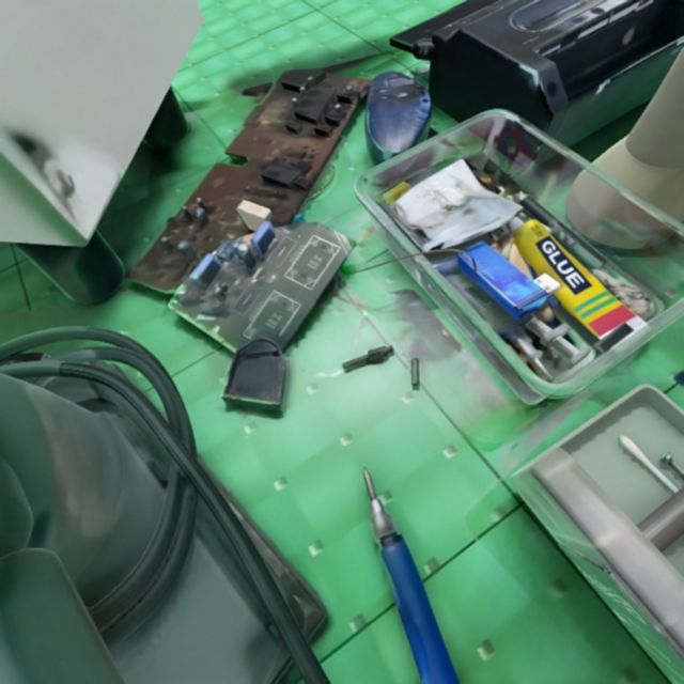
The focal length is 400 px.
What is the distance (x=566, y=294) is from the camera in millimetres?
225

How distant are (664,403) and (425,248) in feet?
0.462

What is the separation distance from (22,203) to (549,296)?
28.3cm

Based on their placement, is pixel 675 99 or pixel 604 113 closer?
pixel 675 99

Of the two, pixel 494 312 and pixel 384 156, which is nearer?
pixel 494 312

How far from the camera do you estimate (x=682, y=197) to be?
0.228 m

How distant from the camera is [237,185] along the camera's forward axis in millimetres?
314

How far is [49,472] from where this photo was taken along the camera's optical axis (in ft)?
0.416

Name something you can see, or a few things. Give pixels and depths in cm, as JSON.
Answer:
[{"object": "brown circuit board", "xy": [251, 192], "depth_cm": 30.7}, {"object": "small black plastic casing", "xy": [263, 389], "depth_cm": 23.4}, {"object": "white plastic packet", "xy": [442, 219], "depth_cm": 24.5}, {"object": "blue screwdriver", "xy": [388, 542], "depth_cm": 18.5}, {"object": "dark circuit board", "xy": [278, 260], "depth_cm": 26.4}]

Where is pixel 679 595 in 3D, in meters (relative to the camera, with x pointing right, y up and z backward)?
(0.081, -0.061, -0.098)

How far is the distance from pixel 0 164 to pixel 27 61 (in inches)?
2.08

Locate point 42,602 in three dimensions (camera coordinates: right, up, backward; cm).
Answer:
(-6.8, -5.9, -9.2)

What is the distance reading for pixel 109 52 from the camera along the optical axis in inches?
9.56

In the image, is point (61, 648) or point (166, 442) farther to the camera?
point (166, 442)

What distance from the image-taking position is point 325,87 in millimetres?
363

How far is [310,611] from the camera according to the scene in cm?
17.4

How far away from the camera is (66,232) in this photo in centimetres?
22.3

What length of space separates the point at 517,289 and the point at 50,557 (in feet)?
0.696
